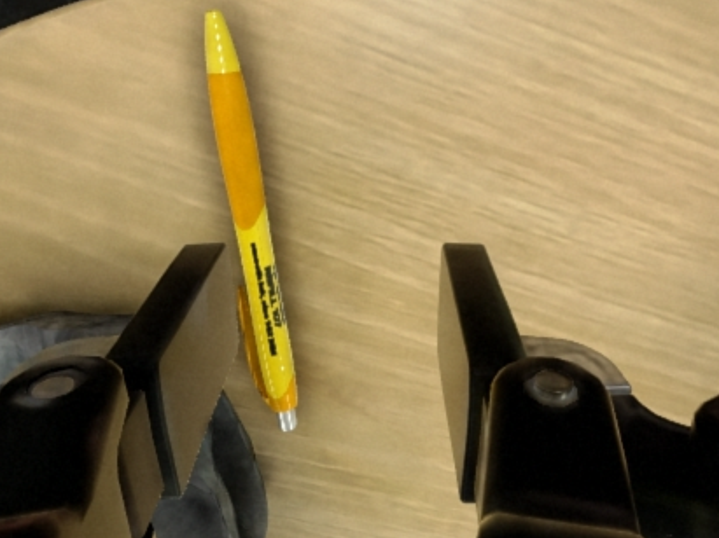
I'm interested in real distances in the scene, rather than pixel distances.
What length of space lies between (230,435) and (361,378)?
52 mm

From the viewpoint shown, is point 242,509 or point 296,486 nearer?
point 242,509

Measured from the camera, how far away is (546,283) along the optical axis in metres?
0.20

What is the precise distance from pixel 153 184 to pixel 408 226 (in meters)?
0.08

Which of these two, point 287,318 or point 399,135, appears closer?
point 399,135

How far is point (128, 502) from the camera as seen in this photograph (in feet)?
0.23

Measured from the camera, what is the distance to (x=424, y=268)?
20.1 centimetres

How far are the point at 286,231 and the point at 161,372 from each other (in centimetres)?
12.5

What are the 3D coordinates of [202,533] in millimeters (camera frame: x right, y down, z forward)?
(-51, 85, 204)

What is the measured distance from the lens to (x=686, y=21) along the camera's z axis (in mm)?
168

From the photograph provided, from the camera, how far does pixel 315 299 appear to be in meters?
0.21

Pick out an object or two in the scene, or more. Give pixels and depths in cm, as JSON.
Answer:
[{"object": "yellow pen", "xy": [228, 89], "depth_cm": 16.8}]

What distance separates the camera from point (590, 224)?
19.4cm

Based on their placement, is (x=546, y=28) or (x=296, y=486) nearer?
(x=546, y=28)

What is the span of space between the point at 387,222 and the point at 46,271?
0.11m

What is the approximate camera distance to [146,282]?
20.4 centimetres

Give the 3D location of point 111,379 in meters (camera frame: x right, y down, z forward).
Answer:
(-0.025, 0.011, 0.064)

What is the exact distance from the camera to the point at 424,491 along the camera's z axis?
240 millimetres
